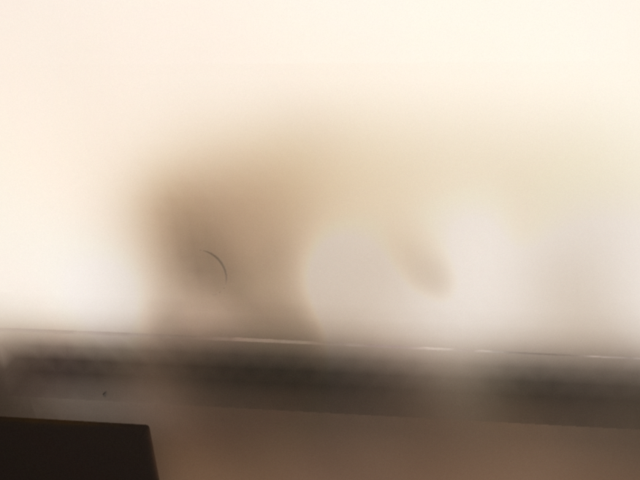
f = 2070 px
Question: Give the depth of the surface at (215, 294) relative to the camera.
Answer: about 2.43 m

Question: Can you tell how far the surface at (194, 335) is from the camera?
Answer: about 2.47 m

Question: Find the distance between the surface at (270, 341) and the camera.
Answer: about 2.44 m

Question: I'd like the distance from the camera to the surface at (180, 338).
Answer: about 2.47 m

Question: Guess how far the surface at (181, 335) is from the lens.
Answer: about 2.47 m

